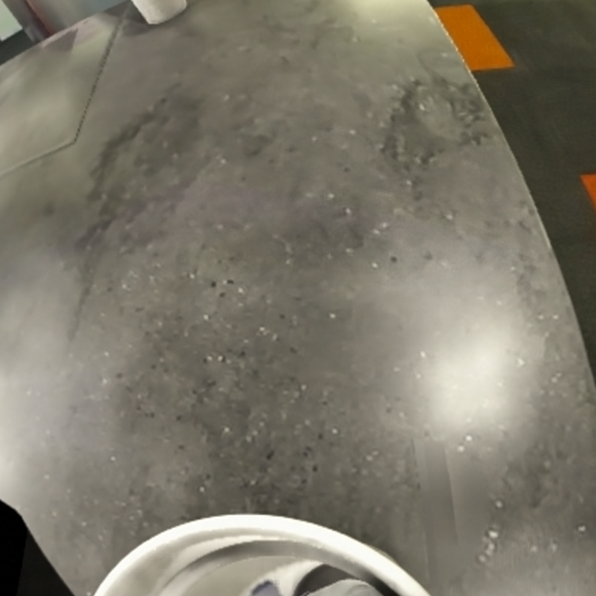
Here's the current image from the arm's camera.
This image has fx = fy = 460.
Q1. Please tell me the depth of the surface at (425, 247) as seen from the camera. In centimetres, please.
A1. About 27.3 centimetres

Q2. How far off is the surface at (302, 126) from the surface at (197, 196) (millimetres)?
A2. About 97 millimetres

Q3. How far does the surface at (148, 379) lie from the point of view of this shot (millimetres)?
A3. About 277 millimetres

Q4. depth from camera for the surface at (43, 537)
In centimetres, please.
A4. About 24.3 centimetres

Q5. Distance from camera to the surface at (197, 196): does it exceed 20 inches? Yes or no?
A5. No

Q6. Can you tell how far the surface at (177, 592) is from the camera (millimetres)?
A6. About 102 millimetres

